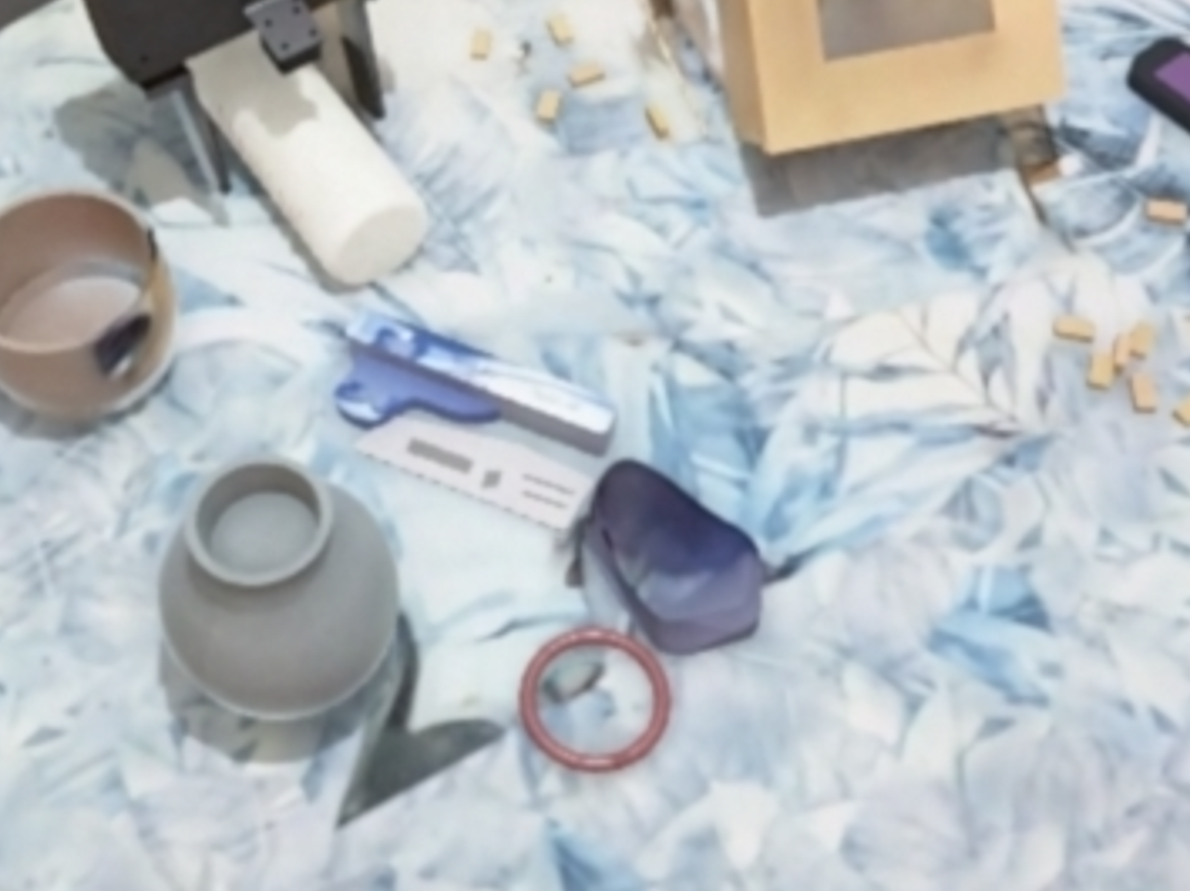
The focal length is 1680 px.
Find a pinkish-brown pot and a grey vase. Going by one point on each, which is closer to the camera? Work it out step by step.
Pinkish-brown pot: at (75, 297), depth ≈ 87.9 cm
Grey vase: at (267, 573), depth ≈ 66.3 cm
Comparison: 66.3 < 87.9
Answer: grey vase
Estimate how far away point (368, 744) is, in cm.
74.8
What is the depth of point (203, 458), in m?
0.833
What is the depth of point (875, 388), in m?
0.849
